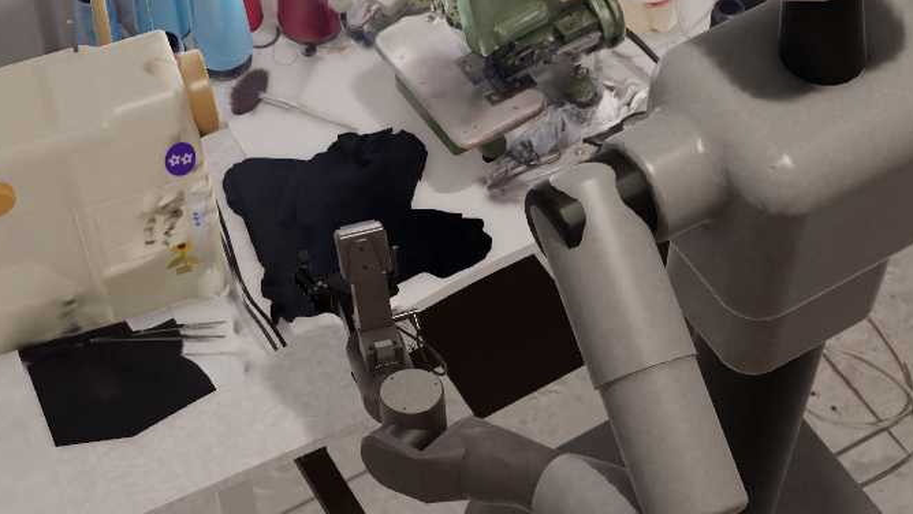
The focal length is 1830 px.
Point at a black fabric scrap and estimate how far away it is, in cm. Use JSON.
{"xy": [81, 395], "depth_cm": 194.8}
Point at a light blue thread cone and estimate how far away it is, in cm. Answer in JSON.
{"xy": [209, 33], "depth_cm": 215.0}
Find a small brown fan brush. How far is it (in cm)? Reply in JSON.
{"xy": [249, 97], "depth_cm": 218.9}
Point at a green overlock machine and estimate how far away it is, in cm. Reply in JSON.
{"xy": [528, 19], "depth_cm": 198.1}
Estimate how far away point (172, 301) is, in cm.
201.1
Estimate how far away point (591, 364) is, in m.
1.507
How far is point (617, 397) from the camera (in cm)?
148.7
